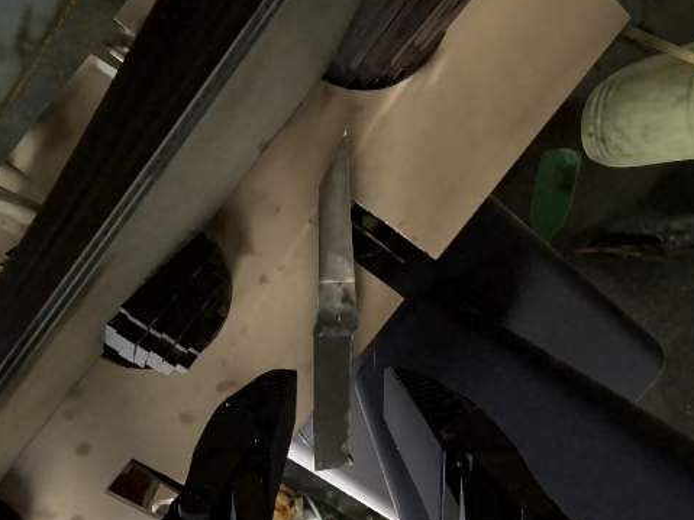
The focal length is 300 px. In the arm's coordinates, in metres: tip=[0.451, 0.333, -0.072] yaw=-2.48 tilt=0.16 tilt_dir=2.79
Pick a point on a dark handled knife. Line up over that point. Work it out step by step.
Dark handled knife: at (333, 216)
Where the gripper would land: (333, 362)
Gap right in the picture ≈ 0.000 m
Gap up in the picture ≈ 0.084 m
Picture right, in the arm's axes = (cos(yaw), sin(yaw)) = (cos(-2.48), sin(-2.48)) = (-0.789, -0.614)
Picture up, in the arm's axes = (-sin(yaw), cos(yaw)) = (0.614, -0.789)
Move = gap right × picture right + gap up × picture up = 0.000 × (-0.789, -0.614) + 0.084 × (0.614, -0.789) = (0.052, -0.066) m
Target = tip + move = (0.451, 0.333) + (0.052, -0.066) = (0.503, 0.267) m
Length of the move = √(0.052² + (-0.066)²) = 0.084 m
Lined up already (within 0.02 m)? 0.084 ≥ 0.02, so no
